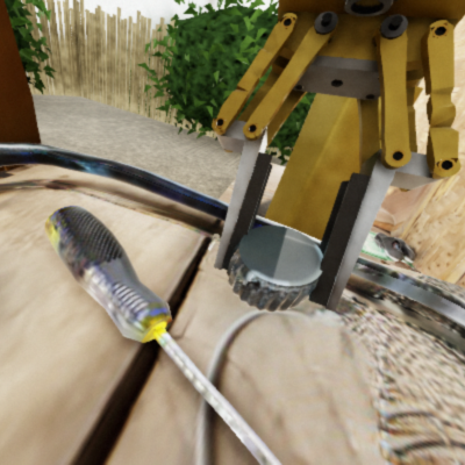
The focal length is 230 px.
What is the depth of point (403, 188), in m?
0.125
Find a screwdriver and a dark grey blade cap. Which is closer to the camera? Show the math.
Screwdriver: at (107, 266), depth ≈ 13.1 cm
Dark grey blade cap: at (269, 272), depth ≈ 10.9 cm
Compare the depths: 10.9 < 13.1
Closer to the camera: dark grey blade cap
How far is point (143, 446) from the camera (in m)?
0.092
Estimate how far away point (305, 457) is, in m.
0.101
